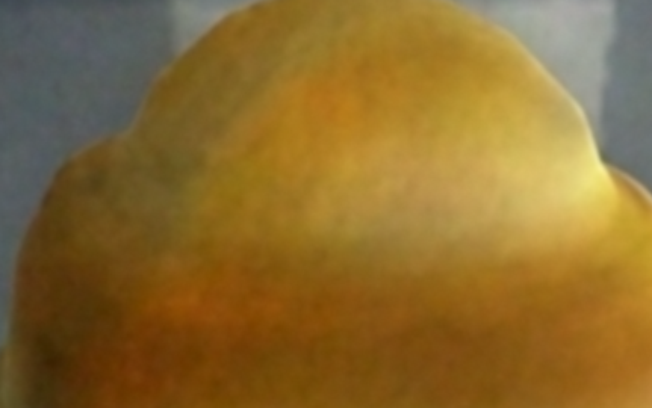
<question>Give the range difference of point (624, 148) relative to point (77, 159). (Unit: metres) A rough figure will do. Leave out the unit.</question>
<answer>0.06</answer>
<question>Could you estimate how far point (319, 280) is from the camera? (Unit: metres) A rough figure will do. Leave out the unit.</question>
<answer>0.08</answer>
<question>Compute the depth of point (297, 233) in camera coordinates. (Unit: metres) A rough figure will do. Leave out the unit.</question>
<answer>0.08</answer>
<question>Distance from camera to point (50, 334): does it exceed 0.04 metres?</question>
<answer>Yep.</answer>
